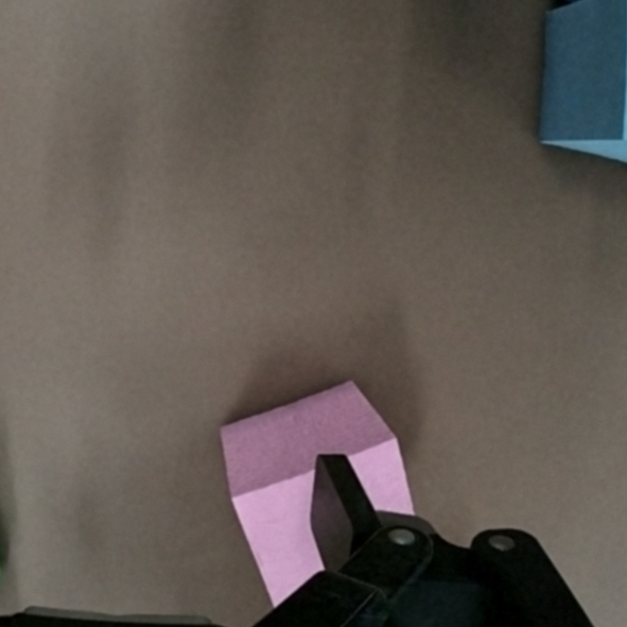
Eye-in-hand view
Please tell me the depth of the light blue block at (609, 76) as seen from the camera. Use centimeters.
20.8 cm
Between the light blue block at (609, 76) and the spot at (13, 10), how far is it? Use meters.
0.234 m
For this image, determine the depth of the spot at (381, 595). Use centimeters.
8.8 cm
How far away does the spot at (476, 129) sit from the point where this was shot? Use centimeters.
25.2 cm
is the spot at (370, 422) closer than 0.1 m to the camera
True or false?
false
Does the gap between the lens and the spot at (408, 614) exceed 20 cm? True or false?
false
